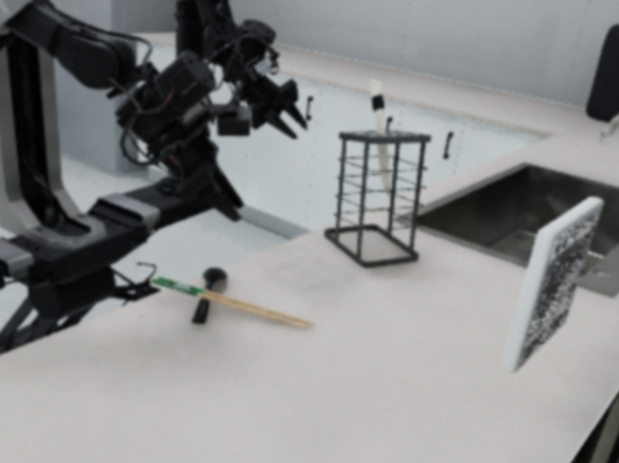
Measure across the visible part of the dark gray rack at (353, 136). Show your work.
Actual size ≈ 14.8 cm
Edges: (337, 194), (421, 203)
Size in pixels = √((421 - 337)² + (203 - 194)²) = 84 px
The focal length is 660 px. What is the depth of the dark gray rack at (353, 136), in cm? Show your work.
Depth = focal length × actual size / size in pixels = 660 × 14.8 / 84 = 116.3 cm
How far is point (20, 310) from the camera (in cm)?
138.6
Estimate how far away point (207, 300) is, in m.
0.95
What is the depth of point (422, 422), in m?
0.77
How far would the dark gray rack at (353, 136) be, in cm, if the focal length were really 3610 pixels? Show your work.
Depth = focal length × actual size / size in pixels = 3610 × 14.8 / 84 = 636.0 cm
